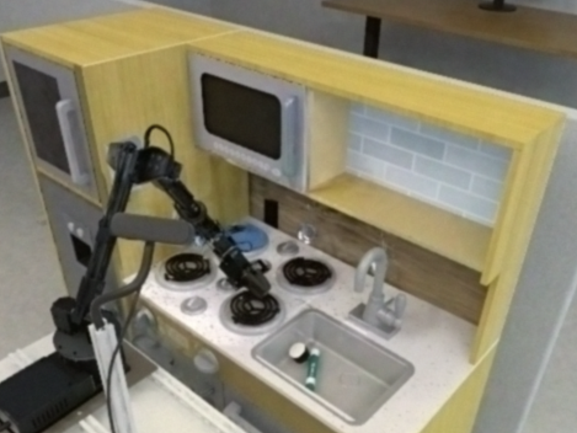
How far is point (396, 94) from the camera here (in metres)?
0.920

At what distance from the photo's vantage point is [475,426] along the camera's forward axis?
133.1cm

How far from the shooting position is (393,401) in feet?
3.105

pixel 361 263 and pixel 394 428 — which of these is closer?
pixel 394 428

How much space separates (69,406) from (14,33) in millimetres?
761

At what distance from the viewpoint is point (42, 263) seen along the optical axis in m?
2.323

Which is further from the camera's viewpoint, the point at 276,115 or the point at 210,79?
the point at 210,79

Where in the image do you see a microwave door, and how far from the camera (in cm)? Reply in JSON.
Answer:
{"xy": [242, 118], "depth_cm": 113.4}

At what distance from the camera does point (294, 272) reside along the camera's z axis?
4.051 feet

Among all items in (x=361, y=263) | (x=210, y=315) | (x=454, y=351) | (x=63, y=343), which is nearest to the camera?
(x=63, y=343)

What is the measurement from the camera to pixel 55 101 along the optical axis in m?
1.118

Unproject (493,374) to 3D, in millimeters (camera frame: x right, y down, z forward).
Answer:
(458, 352, 1237)

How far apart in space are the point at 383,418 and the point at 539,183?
45.0 cm

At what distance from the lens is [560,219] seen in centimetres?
101.2

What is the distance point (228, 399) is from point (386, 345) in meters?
0.335

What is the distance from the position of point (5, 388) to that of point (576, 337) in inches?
72.57

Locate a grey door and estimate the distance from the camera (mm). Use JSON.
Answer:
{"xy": [60, 96], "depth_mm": 1098}

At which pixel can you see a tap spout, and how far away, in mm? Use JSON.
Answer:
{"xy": [361, 278], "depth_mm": 985}

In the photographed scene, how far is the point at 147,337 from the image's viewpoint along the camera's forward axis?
1267 mm

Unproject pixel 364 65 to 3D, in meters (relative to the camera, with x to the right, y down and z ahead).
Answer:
(0.137, -0.266, 1.048)
